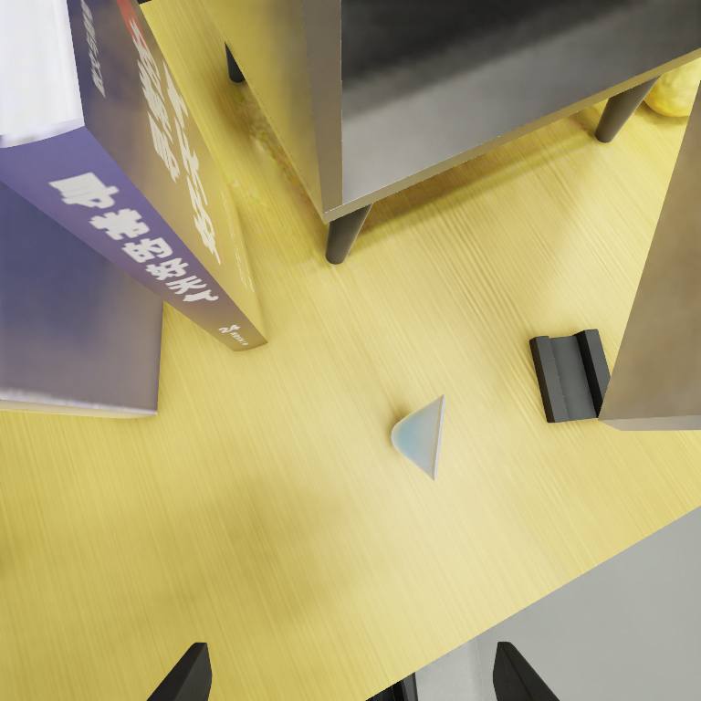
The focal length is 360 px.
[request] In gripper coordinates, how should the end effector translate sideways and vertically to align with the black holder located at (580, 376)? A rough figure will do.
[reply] right by 22 centimetres, down by 3 centimetres
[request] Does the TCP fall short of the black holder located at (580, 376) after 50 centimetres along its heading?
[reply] no
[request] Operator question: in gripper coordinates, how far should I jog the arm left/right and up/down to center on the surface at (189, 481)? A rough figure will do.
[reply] left by 15 centimetres, down by 11 centimetres
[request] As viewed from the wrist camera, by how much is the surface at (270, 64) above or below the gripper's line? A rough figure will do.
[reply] up by 19 centimetres
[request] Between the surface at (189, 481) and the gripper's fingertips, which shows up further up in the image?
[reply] the surface at (189, 481)
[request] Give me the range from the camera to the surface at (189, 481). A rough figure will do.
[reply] approx. 34 centimetres
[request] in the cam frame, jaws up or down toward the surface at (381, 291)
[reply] up
